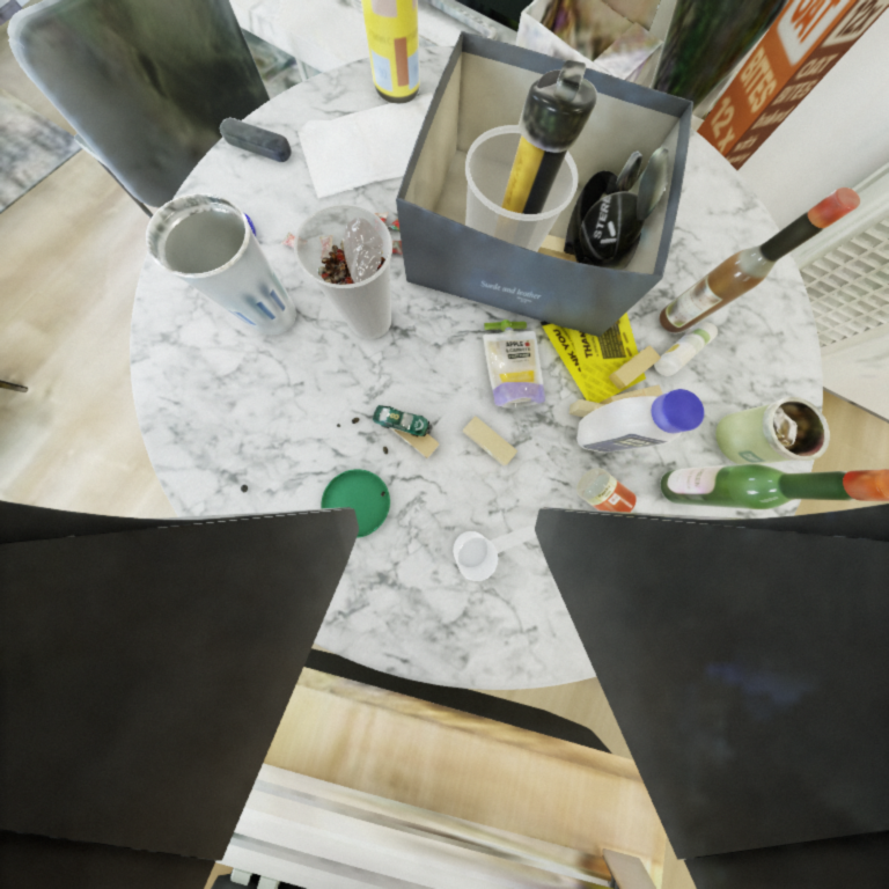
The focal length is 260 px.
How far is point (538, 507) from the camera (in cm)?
35.6
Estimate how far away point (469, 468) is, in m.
0.360
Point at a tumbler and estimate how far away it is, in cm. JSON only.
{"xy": [226, 242], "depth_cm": 31.1}
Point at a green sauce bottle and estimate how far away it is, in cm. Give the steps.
Pixel: (727, 492)
Opposite edges: (757, 464), (757, 509)
Size in the image = 509 - 464 = 45 px
Actual size ≈ 4.5 cm
Distance from the camera = focal length * actual size / size in the image = 260 * 4.5 / 45 = 26.0 cm
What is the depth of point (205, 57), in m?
0.563
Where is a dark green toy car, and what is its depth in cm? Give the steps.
Pixel: (382, 413)
Opposite edges: (374, 413), (429, 429)
Size in the image = sqrt((429 - 374)^2 + (429 - 413)^2) = 57 px
Actual size ≈ 7.3 cm
Distance from the camera = focal length * actual size / size in the image = 260 * 7.3 / 57 = 33.3 cm
